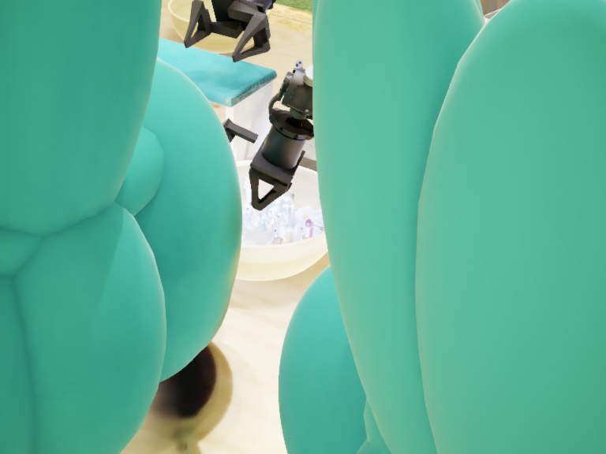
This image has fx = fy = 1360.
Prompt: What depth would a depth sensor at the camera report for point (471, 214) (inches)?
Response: 33.6

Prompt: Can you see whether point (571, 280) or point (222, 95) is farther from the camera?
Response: point (222, 95)

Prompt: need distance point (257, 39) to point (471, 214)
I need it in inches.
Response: 54.8

